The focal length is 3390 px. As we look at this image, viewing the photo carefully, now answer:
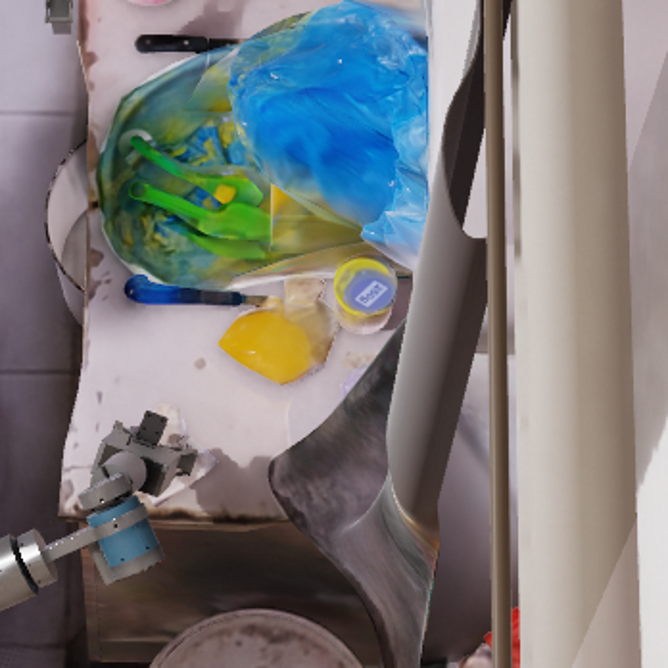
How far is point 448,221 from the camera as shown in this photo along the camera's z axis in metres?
2.842

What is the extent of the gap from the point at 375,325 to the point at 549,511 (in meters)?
1.563

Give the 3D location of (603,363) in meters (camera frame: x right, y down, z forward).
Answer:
(0.178, 0.020, 2.236)

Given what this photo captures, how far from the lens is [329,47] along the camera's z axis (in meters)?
3.995

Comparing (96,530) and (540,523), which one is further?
(96,530)

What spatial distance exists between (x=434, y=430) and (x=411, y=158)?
70.9 centimetres

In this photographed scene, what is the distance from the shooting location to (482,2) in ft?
9.602

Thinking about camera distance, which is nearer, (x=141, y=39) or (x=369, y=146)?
(x=369, y=146)

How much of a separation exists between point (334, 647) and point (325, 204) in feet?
2.133

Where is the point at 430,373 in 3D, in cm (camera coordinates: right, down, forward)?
(8.9, 3.6, 313.0)

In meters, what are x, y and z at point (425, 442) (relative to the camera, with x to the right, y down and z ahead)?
(0.089, 0.105, 3.295)

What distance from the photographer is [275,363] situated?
13.365ft

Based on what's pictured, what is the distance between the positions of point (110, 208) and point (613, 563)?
2061mm

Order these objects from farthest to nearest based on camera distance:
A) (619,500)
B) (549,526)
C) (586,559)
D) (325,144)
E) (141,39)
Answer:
1. (141,39)
2. (325,144)
3. (549,526)
4. (586,559)
5. (619,500)

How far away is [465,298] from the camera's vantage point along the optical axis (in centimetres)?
293.1

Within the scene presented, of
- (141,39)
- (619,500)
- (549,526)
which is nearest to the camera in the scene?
(619,500)

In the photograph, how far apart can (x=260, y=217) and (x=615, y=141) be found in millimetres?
1954

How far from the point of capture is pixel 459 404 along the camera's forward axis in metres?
3.208

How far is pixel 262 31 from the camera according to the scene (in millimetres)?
4113

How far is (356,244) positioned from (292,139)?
0.172 meters

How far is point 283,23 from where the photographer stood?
410.4 cm

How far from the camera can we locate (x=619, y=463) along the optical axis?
2.145 metres

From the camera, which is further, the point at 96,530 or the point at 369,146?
the point at 369,146
